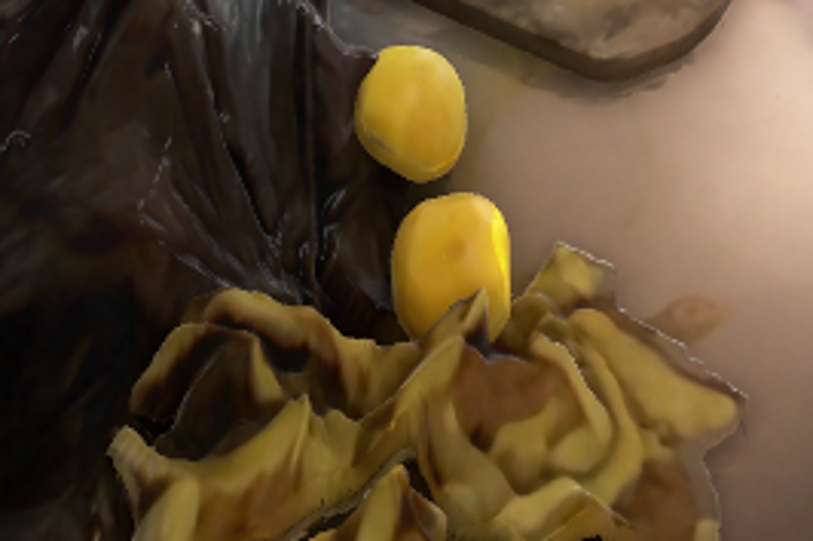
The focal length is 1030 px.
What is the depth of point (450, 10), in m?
0.524
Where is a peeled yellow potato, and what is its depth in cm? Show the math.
Pixel: (414, 102)
Edges: (383, 164), (445, 60)
Apparent size = √((445 − 383)² + (164 − 60)²) = 121 px
Actual size ≈ 5.8 cm
Distance from the camera = focal length × actual size / apparent size = 1030 × 5.8 / 121 = 49.4 cm
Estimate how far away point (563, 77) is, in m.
0.512
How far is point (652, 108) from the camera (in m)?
0.498
